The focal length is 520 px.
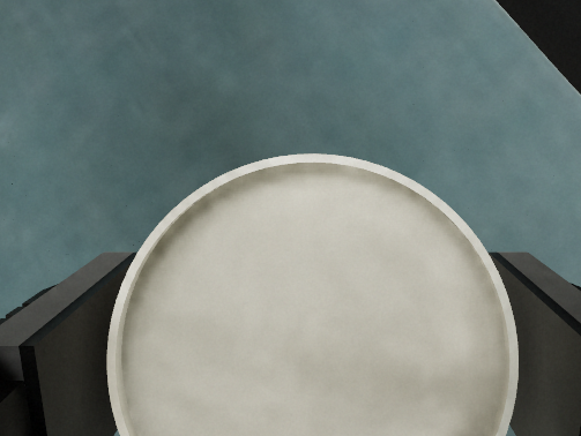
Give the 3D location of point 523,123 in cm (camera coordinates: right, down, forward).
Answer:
(9.2, -3.7, 20.0)

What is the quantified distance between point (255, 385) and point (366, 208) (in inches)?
1.11

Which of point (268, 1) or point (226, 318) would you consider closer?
point (226, 318)

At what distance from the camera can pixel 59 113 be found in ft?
0.748

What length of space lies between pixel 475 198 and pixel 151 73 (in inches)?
5.71

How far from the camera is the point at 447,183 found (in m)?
0.199

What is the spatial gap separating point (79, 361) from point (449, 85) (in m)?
0.184

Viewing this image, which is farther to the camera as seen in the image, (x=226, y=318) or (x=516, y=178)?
(x=516, y=178)

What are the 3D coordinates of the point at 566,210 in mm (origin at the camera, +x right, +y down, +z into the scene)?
(105, -3, 190)

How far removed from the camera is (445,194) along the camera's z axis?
0.198 meters

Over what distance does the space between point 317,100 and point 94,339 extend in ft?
0.534

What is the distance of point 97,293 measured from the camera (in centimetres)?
7.0

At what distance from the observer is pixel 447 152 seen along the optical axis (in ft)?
0.661

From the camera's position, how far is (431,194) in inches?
2.58

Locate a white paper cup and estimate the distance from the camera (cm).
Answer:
(377,353), 6.8 cm

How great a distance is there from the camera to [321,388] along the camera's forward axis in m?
0.068

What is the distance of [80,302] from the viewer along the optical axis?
0.217ft

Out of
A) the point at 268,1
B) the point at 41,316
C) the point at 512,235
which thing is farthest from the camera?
the point at 268,1
